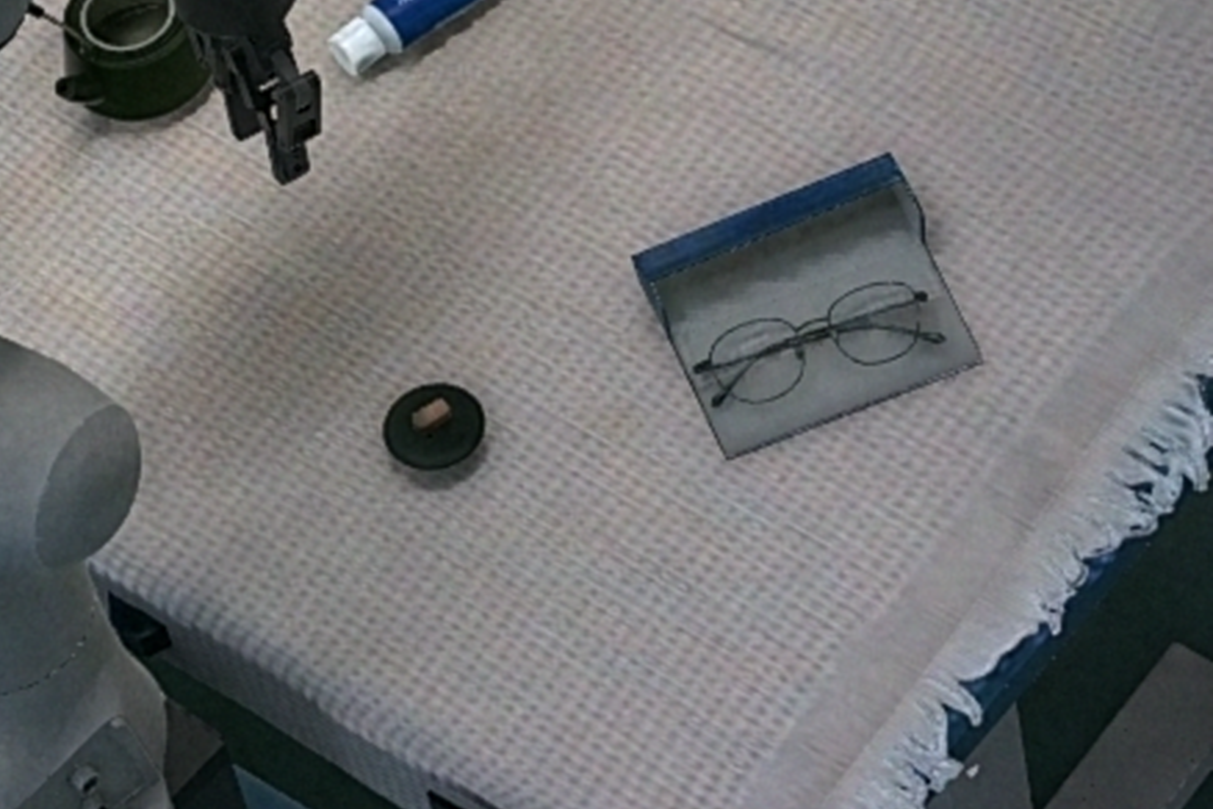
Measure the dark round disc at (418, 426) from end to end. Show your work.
True span ~ 6.1 cm
Endpoints: (382, 426), (484, 426)
Span in the image = 484 - 382 = 102 px
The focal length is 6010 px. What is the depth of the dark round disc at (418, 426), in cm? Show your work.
Depth = focal length * true span / span in the image = 6010 * 6.1 / 102 = 359.4 cm
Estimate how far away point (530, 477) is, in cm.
351.3
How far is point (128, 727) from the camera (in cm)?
336.0
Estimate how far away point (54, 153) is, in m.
3.732
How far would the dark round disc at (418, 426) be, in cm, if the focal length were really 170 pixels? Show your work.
Depth = focal length * true span / span in the image = 170 * 6.1 / 102 = 10.2 cm
